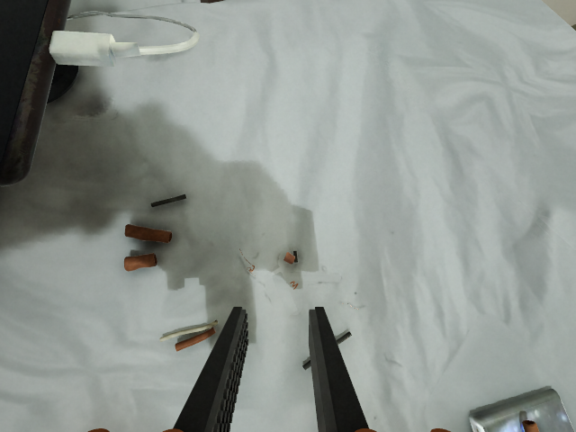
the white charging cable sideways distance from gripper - left 4 centimetres
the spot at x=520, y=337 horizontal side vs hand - right
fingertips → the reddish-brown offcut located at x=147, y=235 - 10 centimetres
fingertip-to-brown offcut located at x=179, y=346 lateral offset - left 6 centimetres
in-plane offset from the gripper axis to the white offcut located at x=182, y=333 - left 6 centimetres, then down 2 centimetres
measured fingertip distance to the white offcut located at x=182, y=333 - 6 centimetres
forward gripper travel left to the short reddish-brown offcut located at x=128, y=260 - 3 centimetres
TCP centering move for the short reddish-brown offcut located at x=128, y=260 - left 9 centimetres, then up 2 centimetres
